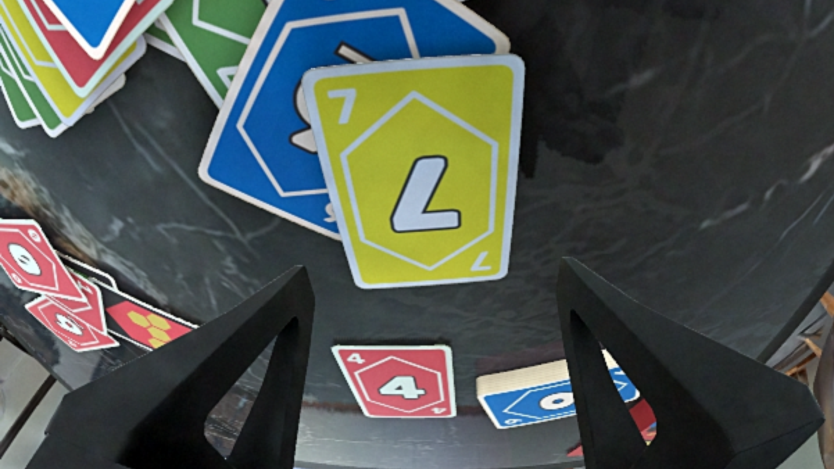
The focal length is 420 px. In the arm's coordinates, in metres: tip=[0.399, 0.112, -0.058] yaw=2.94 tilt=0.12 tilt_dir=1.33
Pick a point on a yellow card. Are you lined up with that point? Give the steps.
Yellow card: pixel (408, 128)
Spot straight below the gripper: (433, 225)
Error right in the picture ≈ -0.004 m
Error up in the picture ≈ 0.036 m
Picture right, in the arm's axes = (cos(yaw), sin(yaw)) = (cos(2.94), sin(2.94)) = (-0.980, 0.200)
Picture up, in the arm's axes = (-sin(yaw), cos(yaw)) = (-0.200, -0.980)
Move = error right · picture right + error up · picture up = -0.004 · (-0.980, 0.200) + 0.036 · (-0.200, -0.980) = (-0.003, -0.036) m
Target = tip + move = (0.399, 0.112) + (-0.003, -0.036) = (0.396, 0.076) m
Distance to move = √((-0.003)² + (-0.036)²) = 0.036 m
Lined up (within 0.02 m)? 0.036 ≥ 0.02, so no
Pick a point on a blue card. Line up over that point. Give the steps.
Blue card: pixel (333, 3)
Spot straight below the gripper: (433, 225)
Error right in the picture ≈ -0.020 m
Error up in the picture ≈ 0.072 m
Picture right, in the arm's axes = (cos(yaw), sin(yaw)) = (cos(2.94), sin(2.94)) = (-0.980, 0.200)
Picture up, in the arm's axes = (-sin(yaw), cos(yaw)) = (-0.200, -0.980)
Move = error right · picture right + error up · picture up = -0.020 · (-0.980, 0.200) + 0.072 · (-0.200, -0.980) = (0.005, -0.075) m
Target = tip + move = (0.399, 0.112) + (0.005, -0.075) = (0.404, 0.037) m
Distance to move = √(0.005² + (-0.075)²) = 0.075 m
Lined up before the move (within 0.02 m)? 0.075 ≥ 0.02, so no
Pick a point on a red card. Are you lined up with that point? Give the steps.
Red card: pixel (386, 371)
Spot straight below the gripper: (433, 225)
Error right in the picture ≈ -0.028 m
Error up in the picture ≈ -0.099 m
Picture right, in the arm's axes = (cos(yaw), sin(yaw)) = (cos(2.94), sin(2.94)) = (-0.980, 0.200)
Picture up, in the arm's axes = (-sin(yaw), cos(yaw)) = (-0.200, -0.980)
Move = error right · picture right + error up · picture up = -0.028 · (-0.980, 0.200) + (-0.099) · (-0.200, -0.980) = (0.047, 0.091) m
Target = tip + move = (0.399, 0.112) + (0.047, 0.091) = (0.446, 0.203) m
Distance to move = √(0.047² + 0.091²) = 0.102 m
Lined up (within 0.02 m)? 0.102 ≥ 0.02, so no
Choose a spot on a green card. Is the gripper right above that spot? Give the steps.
Green card: pixel (49, 121)
Spot straight below the gripper: (433, 225)
Error right in the picture ≈ -0.139 m
Error up in the picture ≈ 0.050 m
Picture right, in the arm's axes = (cos(yaw), sin(yaw)) = (cos(2.94), sin(2.94)) = (-0.980, 0.200)
Picture up, in the arm's axes = (-sin(yaw), cos(yaw)) = (-0.200, -0.980)
Move = error right · picture right + error up · picture up = -0.139 · (-0.980, 0.200) + 0.050 · (-0.200, -0.980) = (0.126, -0.077) m
Target = tip + move = (0.399, 0.112) + (0.126, -0.077) = (0.525, 0.035) m
Distance to move = √(0.126² + (-0.077)²) = 0.148 m
Lined up (within 0.02 m)? 0.148 ≥ 0.02, so no
